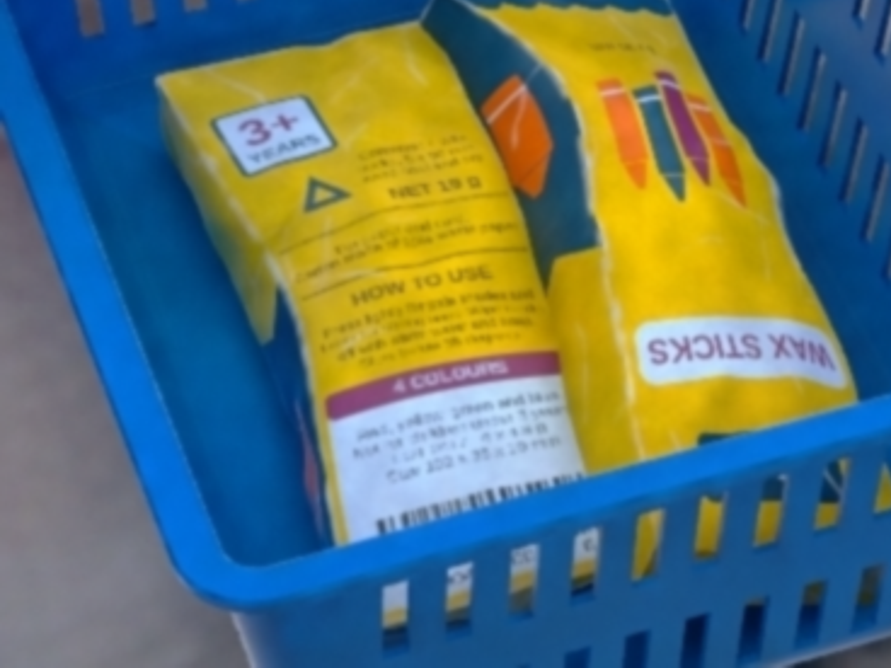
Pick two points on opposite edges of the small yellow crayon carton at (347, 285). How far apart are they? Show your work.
True size ≈ 3.6 cm
Opposite edges: (249, 324), (522, 218)
Size in pixels = √((522 - 249)² + (324 - 218)²) = 293 px
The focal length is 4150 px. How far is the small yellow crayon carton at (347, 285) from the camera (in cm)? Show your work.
Distance from the camera = focal length · true size / size in pixels = 4150 · 3.6 / 293 = 51.0 cm
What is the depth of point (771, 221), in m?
0.51
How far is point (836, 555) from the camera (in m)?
0.46
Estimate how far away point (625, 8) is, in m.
0.54
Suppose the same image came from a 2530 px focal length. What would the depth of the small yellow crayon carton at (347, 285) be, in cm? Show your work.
Distance from the camera = focal length · true size / size in pixels = 2530 · 3.6 / 293 = 31.1 cm
